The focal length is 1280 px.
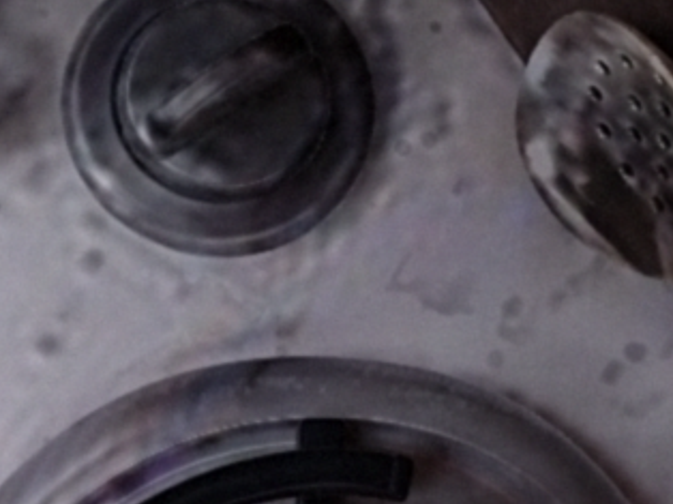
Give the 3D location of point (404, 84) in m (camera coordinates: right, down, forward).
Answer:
(0.012, -0.030, 0.230)

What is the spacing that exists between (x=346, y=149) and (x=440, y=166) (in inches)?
0.74

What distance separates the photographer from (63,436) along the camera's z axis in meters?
0.208

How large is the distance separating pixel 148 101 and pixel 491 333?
7.1 cm

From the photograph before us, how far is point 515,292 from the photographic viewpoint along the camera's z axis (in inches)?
8.90

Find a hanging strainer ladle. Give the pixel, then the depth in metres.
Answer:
(560,153), 0.203 metres

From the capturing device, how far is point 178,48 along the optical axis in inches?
8.48

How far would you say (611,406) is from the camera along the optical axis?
22.4cm

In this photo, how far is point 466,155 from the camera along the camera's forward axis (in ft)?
0.753

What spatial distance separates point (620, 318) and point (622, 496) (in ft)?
0.103

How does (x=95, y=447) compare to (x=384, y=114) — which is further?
(x=384, y=114)

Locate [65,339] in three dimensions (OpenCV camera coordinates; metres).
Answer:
(-0.044, 0.014, 0.216)

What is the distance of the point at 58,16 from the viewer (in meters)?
0.225

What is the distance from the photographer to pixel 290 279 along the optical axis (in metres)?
0.222

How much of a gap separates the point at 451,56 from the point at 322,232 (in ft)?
0.133

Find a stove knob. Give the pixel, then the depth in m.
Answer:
[234, 123], 0.214 m

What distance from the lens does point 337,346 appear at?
0.221 meters
